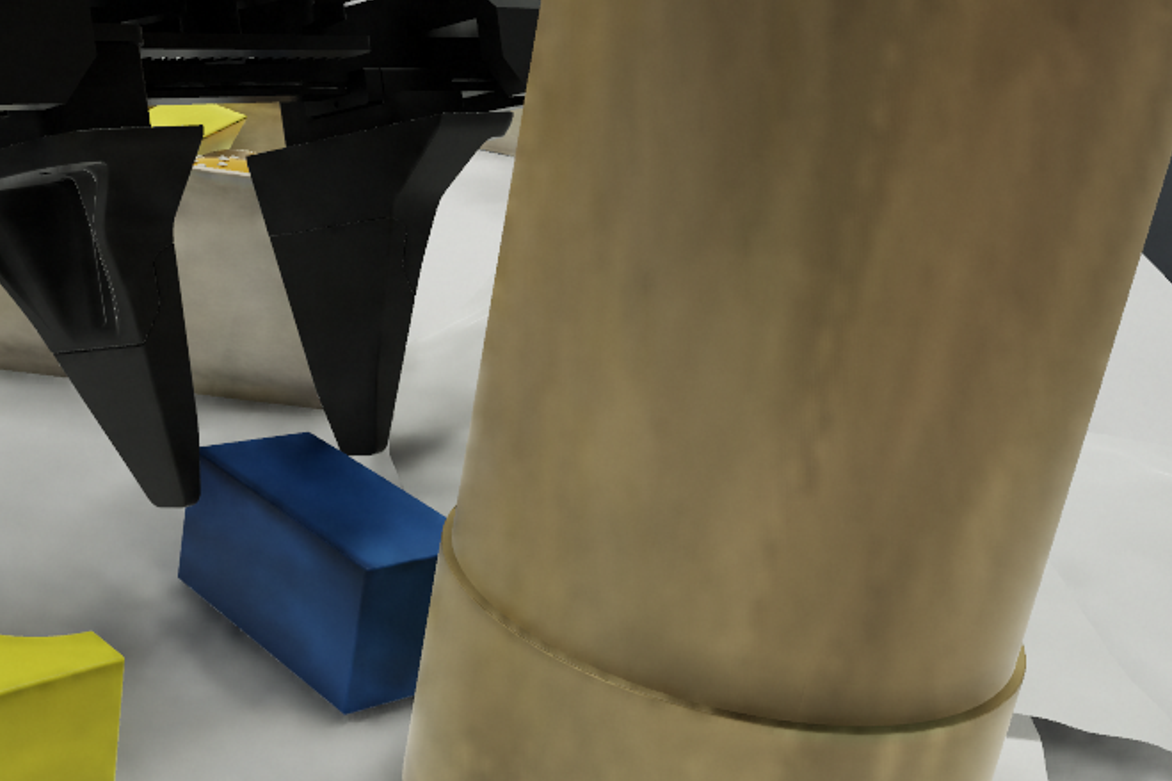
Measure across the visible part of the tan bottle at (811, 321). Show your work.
Physical span ≈ 8.3 cm
Opposite edges: (496, 265), (1104, 374)
Span in pixels = √((1104 − 496)² + (374 − 265)²) = 618 px
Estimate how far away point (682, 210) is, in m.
0.20
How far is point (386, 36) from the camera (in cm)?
35.2
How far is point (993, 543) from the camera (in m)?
0.21
